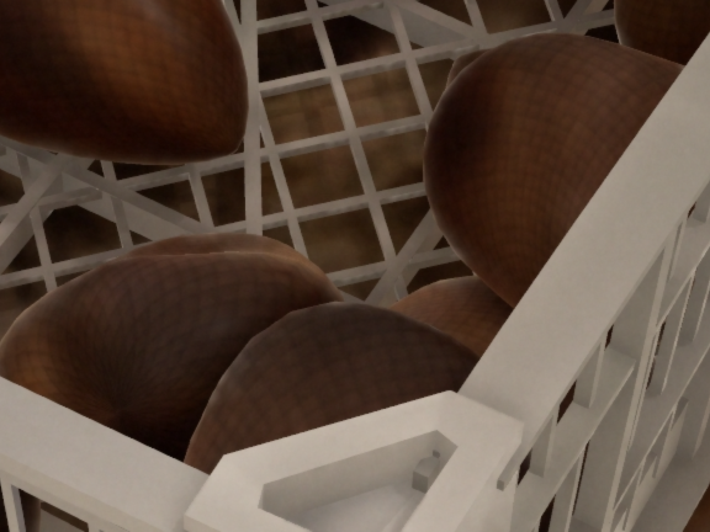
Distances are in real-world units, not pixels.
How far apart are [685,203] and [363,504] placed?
0.057 meters

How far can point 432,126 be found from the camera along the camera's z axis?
0.473 meters

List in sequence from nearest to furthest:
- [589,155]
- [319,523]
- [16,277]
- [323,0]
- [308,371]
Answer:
[319,523] → [308,371] → [589,155] → [16,277] → [323,0]

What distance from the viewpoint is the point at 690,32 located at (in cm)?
51.9

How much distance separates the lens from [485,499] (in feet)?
1.085

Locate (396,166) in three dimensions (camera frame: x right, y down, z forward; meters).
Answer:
(0.008, -0.018, 0.552)

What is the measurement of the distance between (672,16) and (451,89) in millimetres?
66

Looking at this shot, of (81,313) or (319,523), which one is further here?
(81,313)

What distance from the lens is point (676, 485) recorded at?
50.7 centimetres

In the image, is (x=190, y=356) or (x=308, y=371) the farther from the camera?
(x=190, y=356)

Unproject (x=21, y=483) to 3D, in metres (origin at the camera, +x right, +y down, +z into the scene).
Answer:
(-0.039, 0.026, 0.351)

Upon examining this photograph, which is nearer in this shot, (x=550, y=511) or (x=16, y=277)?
(x=550, y=511)

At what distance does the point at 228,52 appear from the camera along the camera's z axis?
1.690 ft

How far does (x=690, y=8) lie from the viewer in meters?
0.518

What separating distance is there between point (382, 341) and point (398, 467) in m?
0.084

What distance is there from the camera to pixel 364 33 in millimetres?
571

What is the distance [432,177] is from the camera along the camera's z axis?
47.1cm

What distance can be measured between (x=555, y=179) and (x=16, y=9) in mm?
108

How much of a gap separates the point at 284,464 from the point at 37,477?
0.028m

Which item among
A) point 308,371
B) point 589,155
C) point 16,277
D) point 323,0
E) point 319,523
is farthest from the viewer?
point 323,0

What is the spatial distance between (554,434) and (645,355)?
0.088 ft

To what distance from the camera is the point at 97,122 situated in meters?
0.511

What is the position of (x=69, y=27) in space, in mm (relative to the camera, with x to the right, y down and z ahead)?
(-48, -40, 506)
